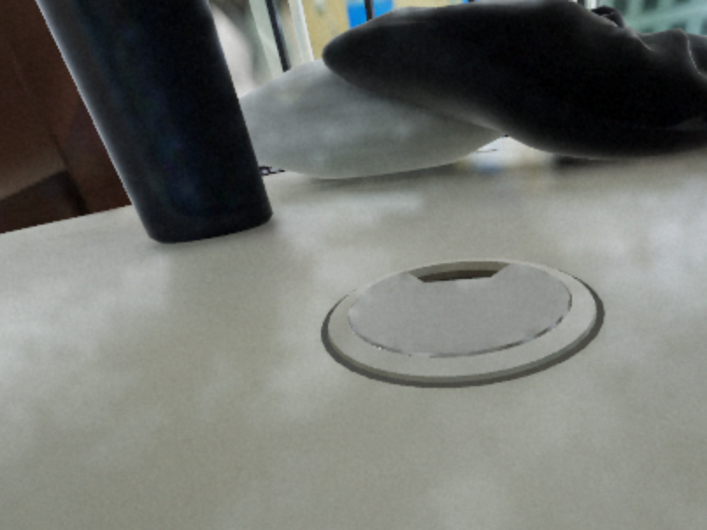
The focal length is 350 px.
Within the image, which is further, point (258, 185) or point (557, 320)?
point (258, 185)

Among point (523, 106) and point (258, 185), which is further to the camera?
point (523, 106)

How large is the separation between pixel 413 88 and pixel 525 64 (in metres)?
0.10

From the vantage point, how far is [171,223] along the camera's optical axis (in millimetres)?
224

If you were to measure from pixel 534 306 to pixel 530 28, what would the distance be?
27.6 cm

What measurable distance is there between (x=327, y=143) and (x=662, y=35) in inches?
13.18

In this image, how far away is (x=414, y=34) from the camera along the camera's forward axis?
28.2 centimetres

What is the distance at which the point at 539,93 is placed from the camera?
0.26 m

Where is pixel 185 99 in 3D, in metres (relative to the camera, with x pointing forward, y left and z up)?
(0.211, 0.078, 0.079)

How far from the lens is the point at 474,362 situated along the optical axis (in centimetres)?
5.4

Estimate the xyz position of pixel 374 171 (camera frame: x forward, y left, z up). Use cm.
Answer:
(47.7, -3.5, 11.7)

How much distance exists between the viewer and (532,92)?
10.34 inches

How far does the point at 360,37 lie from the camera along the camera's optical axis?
0.31 metres

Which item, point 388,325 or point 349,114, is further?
point 349,114

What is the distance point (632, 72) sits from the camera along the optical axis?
0.26 meters

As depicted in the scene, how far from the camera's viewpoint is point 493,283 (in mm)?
82

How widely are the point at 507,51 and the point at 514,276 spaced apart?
24.5 cm
